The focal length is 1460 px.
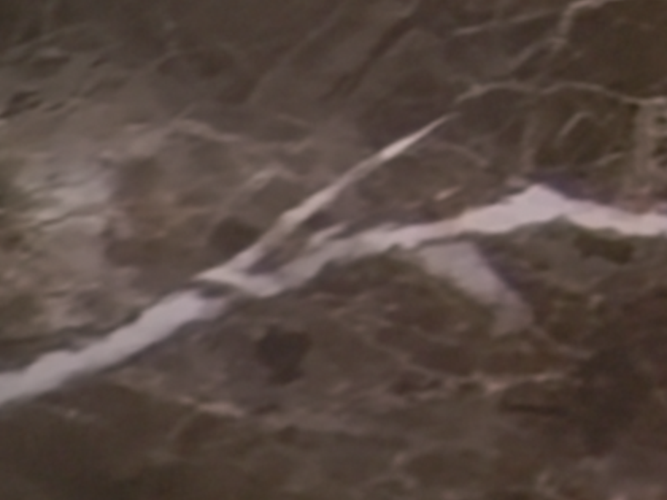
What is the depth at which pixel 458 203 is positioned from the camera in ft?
0.723

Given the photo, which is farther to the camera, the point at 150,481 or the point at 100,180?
the point at 100,180

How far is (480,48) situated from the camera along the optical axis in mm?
237

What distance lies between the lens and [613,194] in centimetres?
22.2

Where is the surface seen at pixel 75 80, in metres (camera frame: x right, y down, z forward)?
(-0.040, -0.026, 0.231)

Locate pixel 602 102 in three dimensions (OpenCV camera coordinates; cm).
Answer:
(4.3, -2.4, 23.2)

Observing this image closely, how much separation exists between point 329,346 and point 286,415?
0.012m

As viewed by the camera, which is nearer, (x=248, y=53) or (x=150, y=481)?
(x=150, y=481)

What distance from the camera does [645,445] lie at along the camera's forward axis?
200 mm

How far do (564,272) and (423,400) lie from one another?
0.100 ft

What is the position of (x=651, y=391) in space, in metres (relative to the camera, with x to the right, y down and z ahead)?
(0.045, 0.020, 0.204)

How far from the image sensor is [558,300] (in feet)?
0.695

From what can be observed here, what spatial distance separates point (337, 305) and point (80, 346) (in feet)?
0.120

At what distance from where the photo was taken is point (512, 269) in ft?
0.704

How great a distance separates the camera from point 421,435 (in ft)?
0.655

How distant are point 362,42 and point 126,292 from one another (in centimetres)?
5.9

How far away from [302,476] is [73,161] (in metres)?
0.062

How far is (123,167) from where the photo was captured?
222mm

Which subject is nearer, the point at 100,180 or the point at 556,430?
the point at 556,430

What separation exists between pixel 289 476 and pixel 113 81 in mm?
72

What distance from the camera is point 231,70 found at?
233 mm
